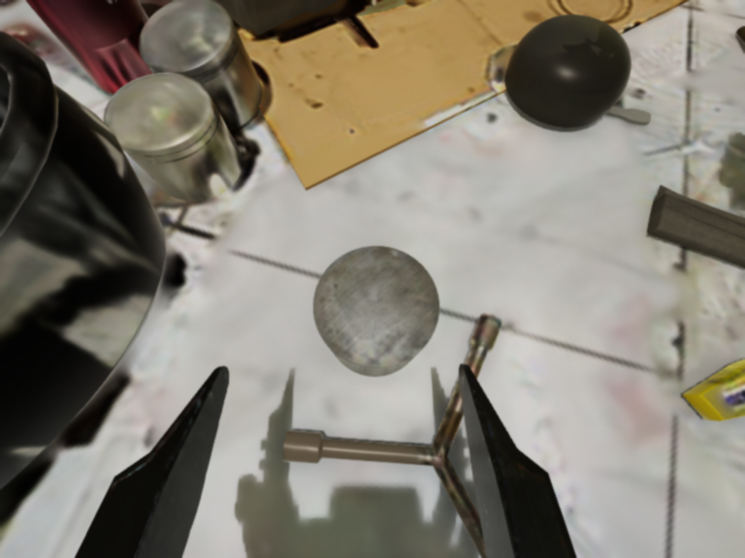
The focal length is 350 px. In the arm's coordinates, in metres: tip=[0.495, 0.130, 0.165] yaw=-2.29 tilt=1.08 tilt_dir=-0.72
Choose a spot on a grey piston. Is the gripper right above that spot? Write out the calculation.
Grey piston: at (390, 311)
Where the gripper would land: (355, 375)
Error right in the picture ≈ 0.016 m
Error up in the picture ≈ 0.022 m
Picture right, in the arm's axes = (cos(yaw), sin(yaw)) = (cos(-2.29), sin(-2.29)) = (-0.659, -0.752)
Picture up, in the arm's axes = (-sin(yaw), cos(yaw)) = (0.752, -0.659)
Move = error right * picture right + error up * picture up = 0.016 * (-0.659, -0.752) + 0.022 * (0.752, -0.659) = (0.006, -0.027) m
Goal = tip + move = (0.495, 0.130) + (0.006, -0.027) = (0.501, 0.103) m
Length of the move = sqrt(0.006^2 + (-0.027)^2) = 0.028 m
Lined up (within 0.02 m)? 0.028 >= 0.02, so no
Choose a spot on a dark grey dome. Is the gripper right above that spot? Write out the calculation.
Dark grey dome: at (557, 70)
Where the gripper would land: (355, 375)
Error right in the picture ≈ 0.124 m
Error up in the picture ≈ 0.183 m
Picture right, in the arm's axes = (cos(yaw), sin(yaw)) = (cos(-2.29), sin(-2.29)) = (-0.659, -0.752)
Picture up, in the arm's axes = (-sin(yaw), cos(yaw)) = (0.752, -0.659)
Move = error right * picture right + error up * picture up = 0.124 * (-0.659, -0.752) + 0.183 * (0.752, -0.659) = (0.056, -0.214) m
Goal = tip + move = (0.495, 0.130) + (0.056, -0.214) = (0.551, -0.084) m
Length of the move = sqrt(0.056^2 + (-0.214)^2) = 0.221 m
Lined up (within 0.02 m)? 0.221 >= 0.02, so no
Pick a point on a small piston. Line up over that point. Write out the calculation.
Small piston: at (186, 123)
Where the gripper would land: (355, 375)
Error right in the picture ≈ -0.090 m
Error up in the picture ≈ 0.125 m
Picture right, in the arm's axes = (cos(yaw), sin(yaw)) = (cos(-2.29), sin(-2.29)) = (-0.659, -0.752)
Picture up, in the arm's axes = (-sin(yaw), cos(yaw)) = (0.752, -0.659)
Move = error right * picture right + error up * picture up = -0.090 * (-0.659, -0.752) + 0.125 * (0.752, -0.659) = (0.153, -0.015) m
Goal = tip + move = (0.495, 0.130) + (0.153, -0.015) = (0.648, 0.115) m
Length of the move = sqrt(0.153^2 + (-0.015)^2) = 0.154 m
Lined up before moving (within 0.02 m)? 0.154 >= 0.02, so no
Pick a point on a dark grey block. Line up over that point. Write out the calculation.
Dark grey block: at (715, 225)
Where the gripper would land: (355, 375)
Error right in the picture ≈ 0.213 m
Error up in the picture ≈ 0.087 m
Picture right, in the arm's axes = (cos(yaw), sin(yaw)) = (cos(-2.29), sin(-2.29)) = (-0.659, -0.752)
Picture up, in the arm's axes = (-sin(yaw), cos(yaw)) = (0.752, -0.659)
Move = error right * picture right + error up * picture up = 0.213 * (-0.659, -0.752) + 0.087 * (0.752, -0.659) = (-0.075, -0.218) m
Goal = tip + move = (0.495, 0.130) + (-0.075, -0.218) = (0.420, -0.088) m
Length of the move = sqrt((-0.075)^2 + (-0.218)^2) = 0.231 m
Lined up before moving (within 0.02 m)? 0.231 >= 0.02, so no
